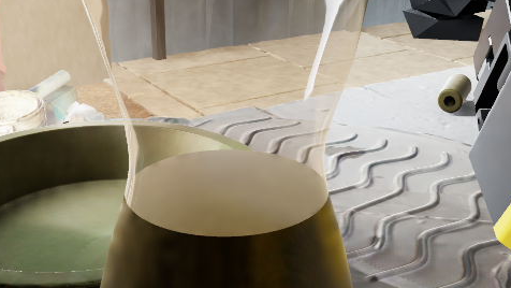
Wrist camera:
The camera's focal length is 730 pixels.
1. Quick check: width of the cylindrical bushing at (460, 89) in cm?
1.5 cm
